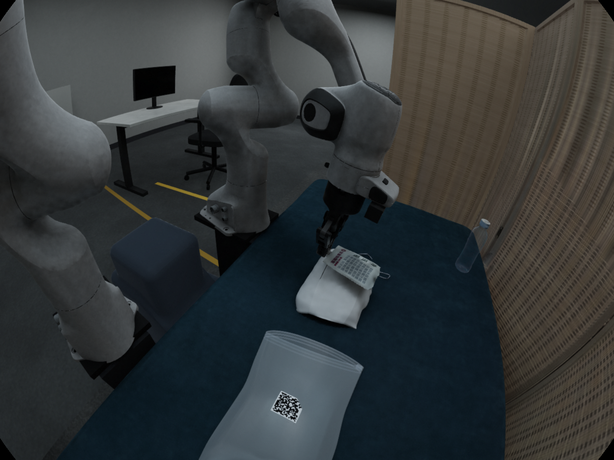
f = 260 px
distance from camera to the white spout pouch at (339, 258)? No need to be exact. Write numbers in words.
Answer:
fifty-three centimetres
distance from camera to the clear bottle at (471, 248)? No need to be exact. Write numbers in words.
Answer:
sixty-four centimetres
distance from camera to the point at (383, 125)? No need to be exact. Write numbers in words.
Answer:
thirty-four centimetres
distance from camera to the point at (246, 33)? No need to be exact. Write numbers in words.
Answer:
forty-five centimetres
